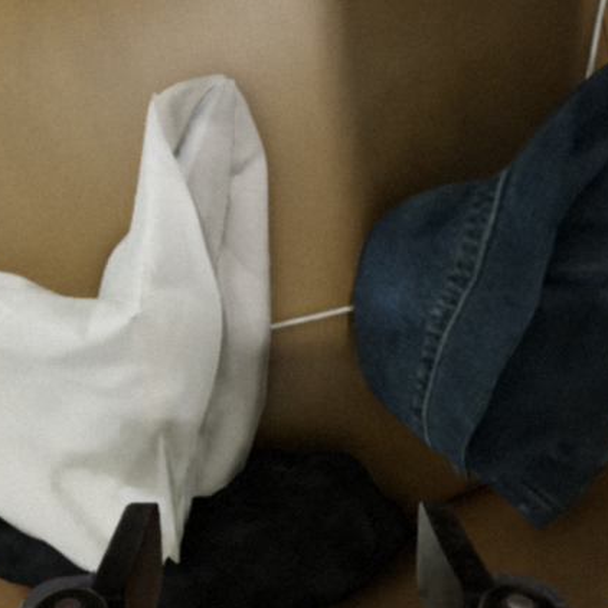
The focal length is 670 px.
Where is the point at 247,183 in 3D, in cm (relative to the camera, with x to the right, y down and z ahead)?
(-3.4, -7.1, 39.7)

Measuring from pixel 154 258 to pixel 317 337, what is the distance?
17.2cm

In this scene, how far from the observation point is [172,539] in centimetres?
43.0

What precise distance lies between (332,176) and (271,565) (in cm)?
26.1

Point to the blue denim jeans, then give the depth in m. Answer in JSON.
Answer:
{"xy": [513, 330], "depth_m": 0.356}

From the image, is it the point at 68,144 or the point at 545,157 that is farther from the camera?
the point at 68,144

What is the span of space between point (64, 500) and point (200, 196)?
21.8 cm

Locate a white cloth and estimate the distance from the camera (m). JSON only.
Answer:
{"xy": [55, 391], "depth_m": 0.363}

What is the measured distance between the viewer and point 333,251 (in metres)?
0.441

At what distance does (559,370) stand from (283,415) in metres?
0.190

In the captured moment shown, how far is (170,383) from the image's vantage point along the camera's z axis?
35.5 centimetres

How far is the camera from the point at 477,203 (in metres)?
0.353

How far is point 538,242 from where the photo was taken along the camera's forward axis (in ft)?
1.127

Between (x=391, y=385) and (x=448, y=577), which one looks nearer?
(x=448, y=577)

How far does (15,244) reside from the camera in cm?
41.8

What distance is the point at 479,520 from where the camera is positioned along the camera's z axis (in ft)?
1.711

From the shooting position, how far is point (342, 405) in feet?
1.609

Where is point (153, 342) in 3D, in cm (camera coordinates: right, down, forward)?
(-7.3, 1.9, 32.1)

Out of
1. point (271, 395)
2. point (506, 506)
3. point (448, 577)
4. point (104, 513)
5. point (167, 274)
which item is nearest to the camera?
point (448, 577)
